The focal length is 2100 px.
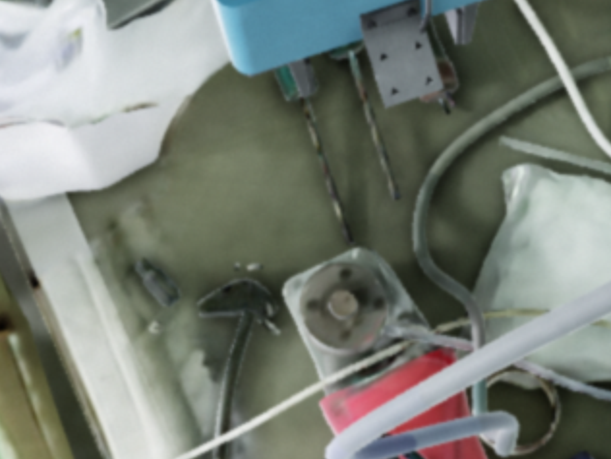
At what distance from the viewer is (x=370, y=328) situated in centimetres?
105.1

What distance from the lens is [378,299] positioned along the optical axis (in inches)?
41.50

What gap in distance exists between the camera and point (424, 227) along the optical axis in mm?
1148

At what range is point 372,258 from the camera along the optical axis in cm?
109.3

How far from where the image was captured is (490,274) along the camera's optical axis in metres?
1.140

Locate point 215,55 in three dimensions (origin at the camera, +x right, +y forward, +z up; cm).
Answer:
(-4.7, 108.9, 9.0)

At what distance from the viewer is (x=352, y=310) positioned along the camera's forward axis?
1.046 metres

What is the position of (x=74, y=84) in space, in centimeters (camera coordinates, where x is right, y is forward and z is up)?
(-11.5, 104.0, 7.2)

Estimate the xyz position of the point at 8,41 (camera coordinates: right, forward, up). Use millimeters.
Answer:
(-150, 1061, 95)

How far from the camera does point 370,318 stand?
1.052 meters

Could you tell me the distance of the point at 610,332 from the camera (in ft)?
3.693

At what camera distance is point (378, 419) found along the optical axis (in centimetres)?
55.6
